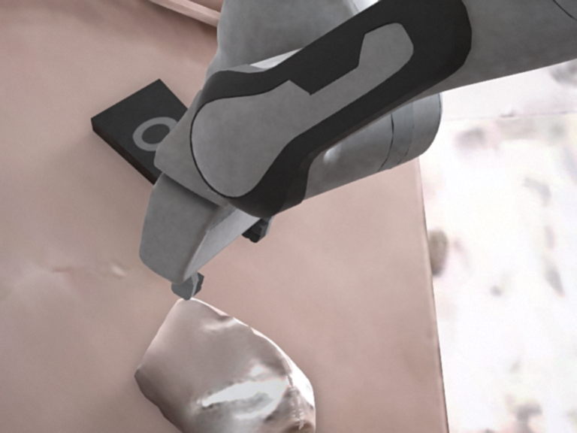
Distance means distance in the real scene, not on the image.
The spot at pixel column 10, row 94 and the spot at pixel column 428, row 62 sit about 0.65 m from each other.
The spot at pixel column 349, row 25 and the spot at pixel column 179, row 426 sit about 0.48 m from each other.
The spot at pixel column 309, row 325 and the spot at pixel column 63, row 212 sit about 0.23 m from each other.
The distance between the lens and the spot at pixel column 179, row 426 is 1.78 m.
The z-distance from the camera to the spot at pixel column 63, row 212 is 1.88 m.
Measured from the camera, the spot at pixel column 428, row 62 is 1.37 m away.
